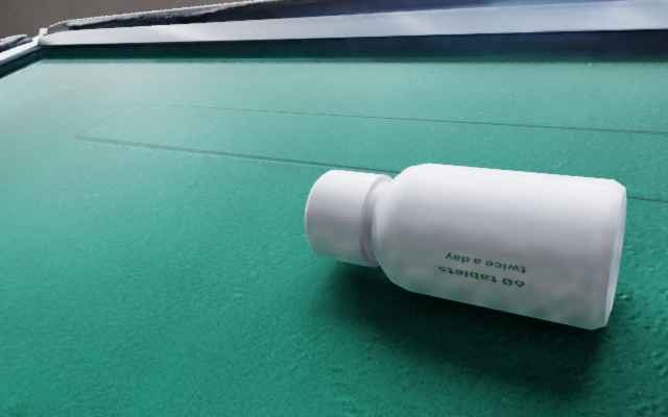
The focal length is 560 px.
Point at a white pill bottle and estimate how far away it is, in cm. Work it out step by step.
Location: (428, 220)
Endpoints: (305, 217), (620, 256)
Span in pixels = √((620 − 305)² + (256 − 217)²) = 317 px
Real span ≈ 8.8 cm
Depth = focal length × real span / span in pixels = 560 × 8.8 / 317 = 15.5 cm
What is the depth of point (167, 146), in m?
0.310
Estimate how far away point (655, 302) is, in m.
0.156
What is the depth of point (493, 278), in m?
0.144
